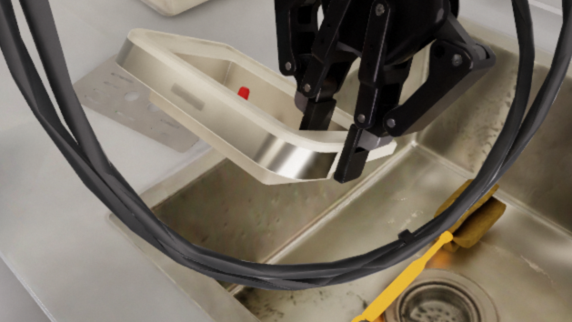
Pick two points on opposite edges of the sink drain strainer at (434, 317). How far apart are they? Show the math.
Real span ≈ 7.8 cm
Opposite edges: (401, 317), (479, 317)
Apparent span = 479 - 401 = 78 px
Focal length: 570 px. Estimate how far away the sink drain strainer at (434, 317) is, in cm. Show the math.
Distance = focal length * real span / apparent span = 570 * 7.8 / 78 = 57.0 cm
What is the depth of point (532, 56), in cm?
20.2
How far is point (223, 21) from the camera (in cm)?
64.0
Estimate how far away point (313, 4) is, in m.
0.338
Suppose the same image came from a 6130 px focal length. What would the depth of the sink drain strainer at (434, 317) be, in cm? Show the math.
Distance = focal length * real span / apparent span = 6130 * 7.8 / 78 = 613.0 cm
